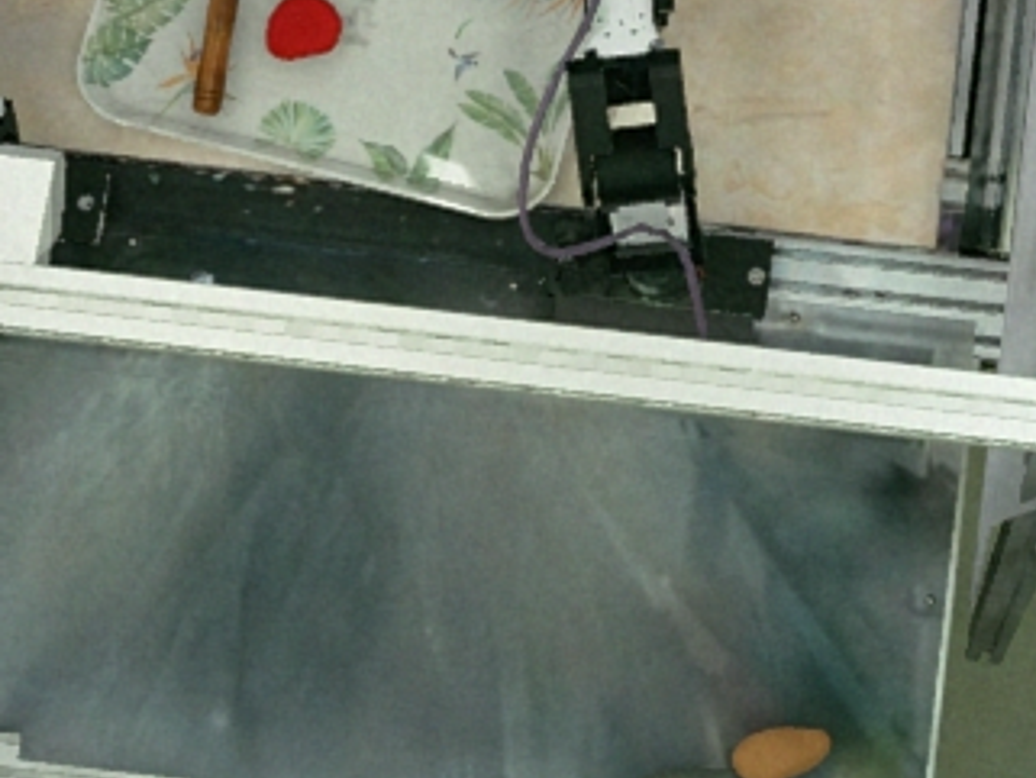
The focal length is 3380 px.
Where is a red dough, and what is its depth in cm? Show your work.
Pixel: (292, 37)
Opposite edges: (268, 25), (341, 25)
Size in pixels = 341 - 268 = 73 px
Actual size ≈ 6.7 cm
Depth = focal length × actual size / size in pixels = 3380 × 6.7 / 73 = 310.2 cm
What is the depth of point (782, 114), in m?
3.111
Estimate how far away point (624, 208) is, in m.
2.736
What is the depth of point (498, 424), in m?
3.049
